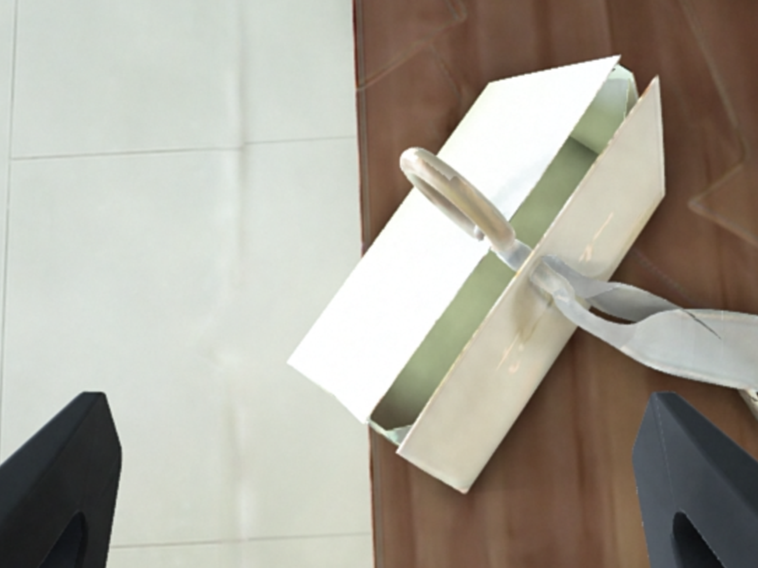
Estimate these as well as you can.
To grasp the cream gift box located at column 439, row 335, the jaws have to slide right.
The Euclidean distance from the gripper fingertips to point column 425, row 185 is 12.2 centimetres.
In the gripper's forward direction, the gap from the tips to the cream gift box located at column 439, row 335 measures 13.0 centimetres.
The camera sees point column 508, row 353 at a depth of 23.3 centimetres.
The left-right offset of point column 508, row 353 with respect to the end effector is 4.1 centimetres to the right.
The approach-axis offset between the TCP and point column 403, row 158 is 10.8 centimetres.
